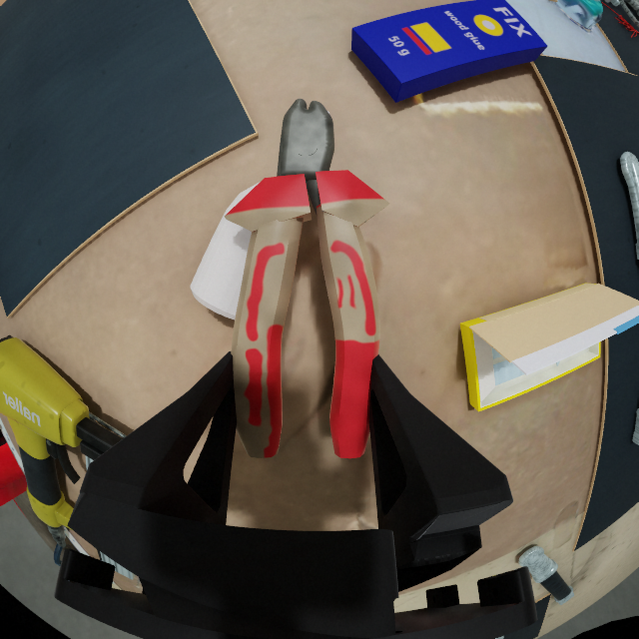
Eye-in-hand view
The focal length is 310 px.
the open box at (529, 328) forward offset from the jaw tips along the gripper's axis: 1.9 centimetres
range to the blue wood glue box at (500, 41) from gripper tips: 23.1 centimetres
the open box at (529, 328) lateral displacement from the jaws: 12.0 centimetres to the right
